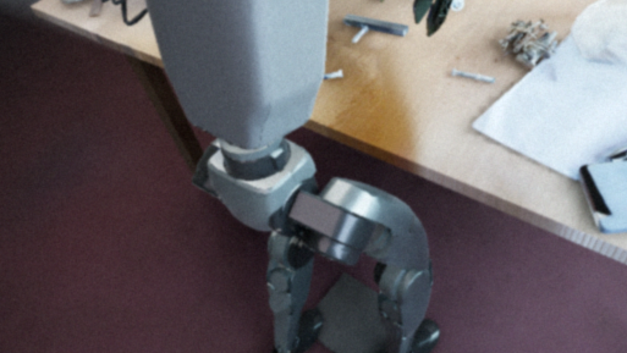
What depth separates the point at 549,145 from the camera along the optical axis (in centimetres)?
59.0

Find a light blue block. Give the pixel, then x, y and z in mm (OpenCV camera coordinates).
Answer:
[621,200], at (333, 26, 514)

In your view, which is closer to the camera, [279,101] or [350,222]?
[279,101]

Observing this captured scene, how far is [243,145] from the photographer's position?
1.829 ft

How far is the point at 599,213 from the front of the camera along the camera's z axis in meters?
0.509

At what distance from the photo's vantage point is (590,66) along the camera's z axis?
0.668m

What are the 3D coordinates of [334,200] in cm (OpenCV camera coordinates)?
(2.8, 3.3, 65.3)

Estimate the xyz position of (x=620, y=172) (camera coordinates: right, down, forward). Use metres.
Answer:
(0.346, -0.004, 0.536)

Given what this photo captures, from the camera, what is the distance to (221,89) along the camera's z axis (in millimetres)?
526

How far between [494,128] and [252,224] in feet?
1.159

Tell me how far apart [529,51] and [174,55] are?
19.21 inches

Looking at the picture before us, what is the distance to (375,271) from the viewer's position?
928mm

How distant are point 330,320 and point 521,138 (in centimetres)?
82.1

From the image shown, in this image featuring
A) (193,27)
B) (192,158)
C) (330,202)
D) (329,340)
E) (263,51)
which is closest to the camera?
(263,51)

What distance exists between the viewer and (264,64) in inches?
18.77

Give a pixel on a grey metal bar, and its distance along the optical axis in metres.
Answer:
(386,26), 0.808 metres

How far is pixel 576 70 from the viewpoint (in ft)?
2.190

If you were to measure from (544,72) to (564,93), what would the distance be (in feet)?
0.156

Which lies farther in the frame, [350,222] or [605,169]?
[350,222]
